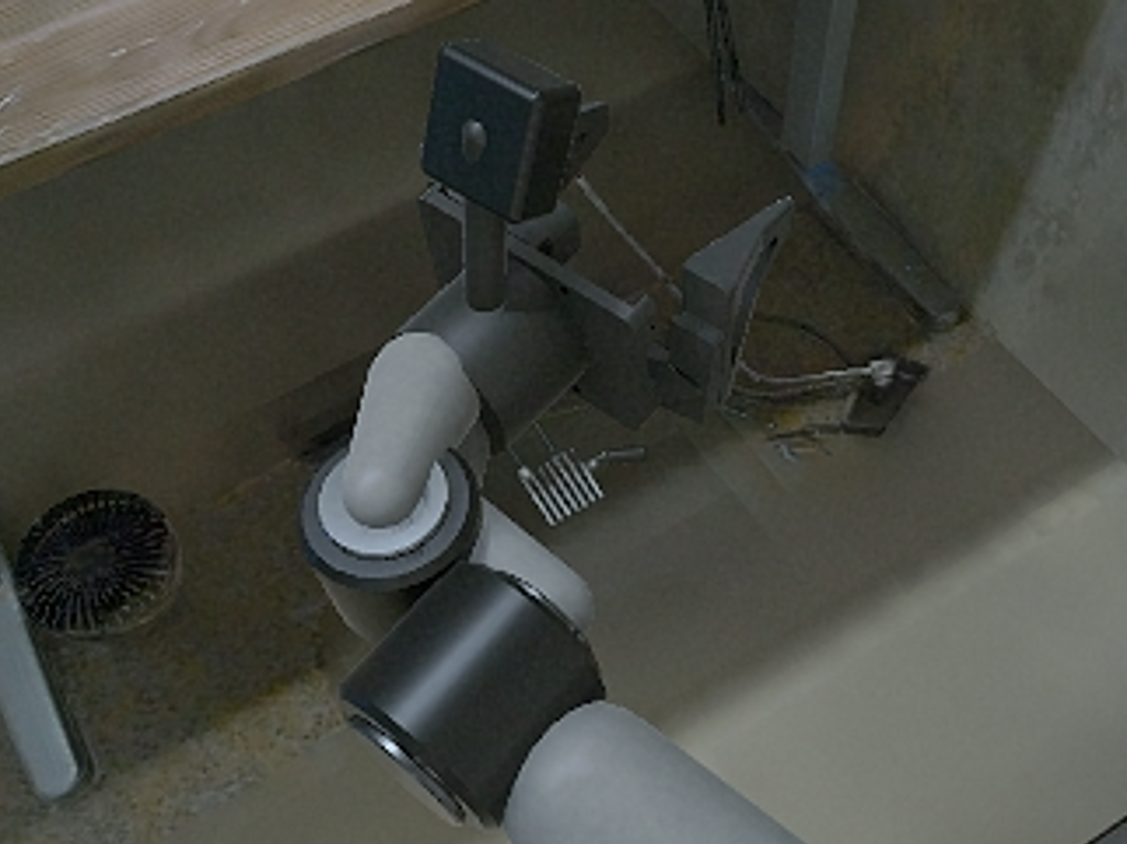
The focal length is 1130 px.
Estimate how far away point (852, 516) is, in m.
1.559
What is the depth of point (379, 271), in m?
1.822
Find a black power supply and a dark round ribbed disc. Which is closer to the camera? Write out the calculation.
Black power supply: at (859, 411), depth ≈ 161.8 cm
Dark round ribbed disc: at (64, 583), depth ≈ 145.2 cm
Depths: 145.2 < 161.8
Closer: dark round ribbed disc
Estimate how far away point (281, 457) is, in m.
1.644
